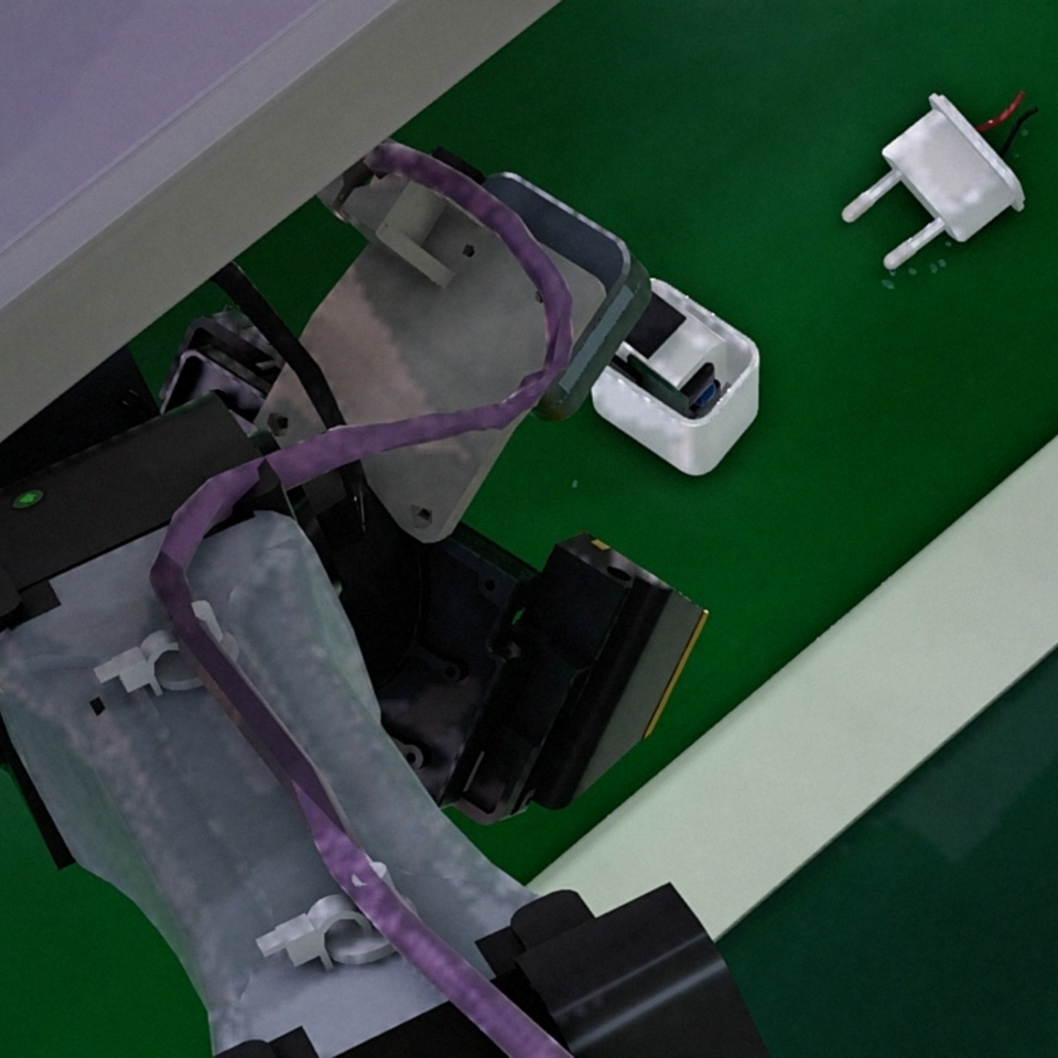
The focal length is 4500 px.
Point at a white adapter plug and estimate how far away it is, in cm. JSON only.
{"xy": [952, 183], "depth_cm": 117.2}
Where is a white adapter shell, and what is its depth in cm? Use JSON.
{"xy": [705, 446], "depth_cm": 114.1}
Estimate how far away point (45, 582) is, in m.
0.815
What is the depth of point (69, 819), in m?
0.809
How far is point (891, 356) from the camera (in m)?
1.171
